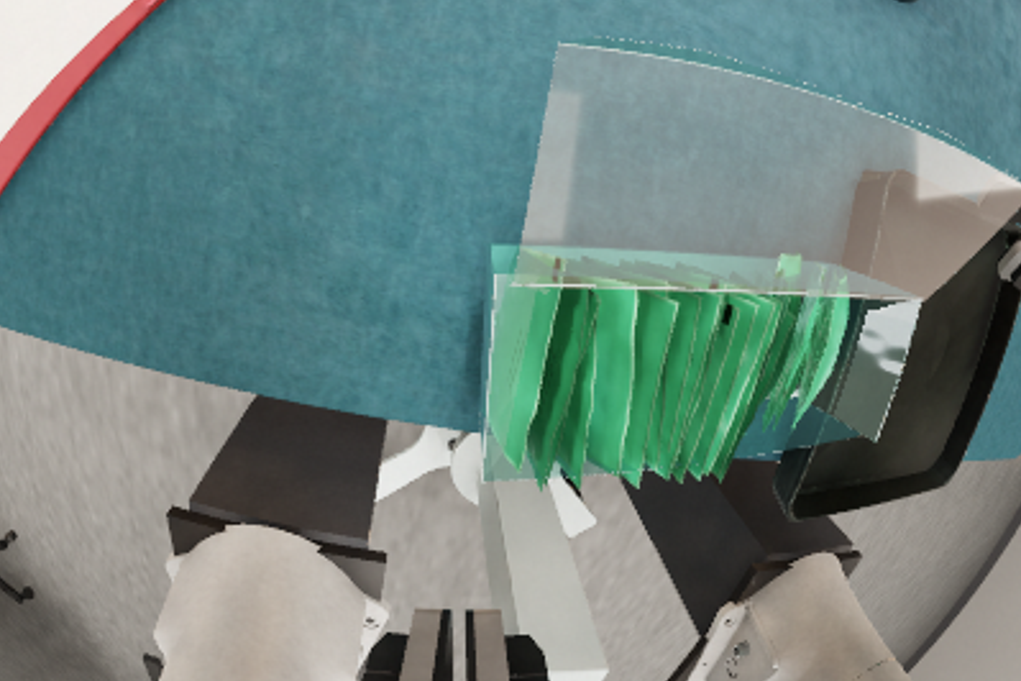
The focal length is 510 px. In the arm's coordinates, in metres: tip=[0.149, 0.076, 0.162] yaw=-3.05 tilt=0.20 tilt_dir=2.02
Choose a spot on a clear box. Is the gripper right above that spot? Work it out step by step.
Clear box: pixel (699, 154)
Spot straight below the gripper: (442, 309)
Gap right in the image ≈ 0.078 m
Gap up in the image ≈ 0.089 m
Image right, in the arm's axes = (cos(yaw), sin(yaw)) = (cos(-3.05), sin(-3.05)) = (-0.996, -0.091)
Image up, in the arm's axes = (-sin(yaw), cos(yaw)) = (0.091, -0.996)
Move = gap right × image right + gap up × image up = 0.078 × (-0.996, -0.091) + 0.089 × (0.091, -0.996) = (-0.070, -0.096) m
Goal = tip + move = (0.149, 0.076) + (-0.070, -0.096) = (0.079, -0.020) m
Length of the move = √((-0.070)² + (-0.096)²) = 0.119 m
Lined up (within 0.02 m)? 0.119 ≥ 0.02, so no
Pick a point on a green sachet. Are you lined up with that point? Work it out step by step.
Green sachet: pixel (538, 323)
Spot straight below the gripper: (442, 309)
Gap right in the image ≈ 0.041 m
Gap up in the image ≈ 0.016 m (as if seen from straight overhead; perspective puts the point's pixel below the landing spot)
Image right, in the arm's axes = (cos(yaw), sin(yaw)) = (cos(-3.05), sin(-3.05)) = (-0.996, -0.091)
Image up, in the arm's axes = (-sin(yaw), cos(yaw)) = (0.091, -0.996)
Move = gap right × image right + gap up × image up = 0.041 × (-0.996, -0.091) + 0.016 × (0.091, -0.996) = (-0.039, -0.020) m
Goal = tip + move = (0.149, 0.076) + (-0.039, -0.020) = (0.110, 0.056) m
Length of the move = √((-0.039)² + (-0.020)²) = 0.044 m
Lined up (within 0.02 m)? 0.044 ≥ 0.02, so no
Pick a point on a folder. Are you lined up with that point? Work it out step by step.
Folder: pixel (14, 47)
Spot straight below the gripper: (442, 309)
Gap right in the image ≈ -0.284 m
Gap up in the image ≈ 0.190 m
Image right, in the arm's axes = (cos(yaw), sin(yaw)) = (cos(-3.05), sin(-3.05)) = (-0.996, -0.091)
Image up, in the arm's axes = (-sin(yaw), cos(yaw)) = (0.091, -0.996)
Move = gap right × image right + gap up × image up = -0.284 × (-0.996, -0.091) + 0.190 × (0.091, -0.996) = (0.300, -0.163) m
Goal = tip + move = (0.149, 0.076) + (0.300, -0.163) = (0.449, -0.087) m
Length of the move = √(0.300² + (-0.163)²) = 0.341 m
Lined up (within 0.02 m)? 0.341 ≥ 0.02, so no
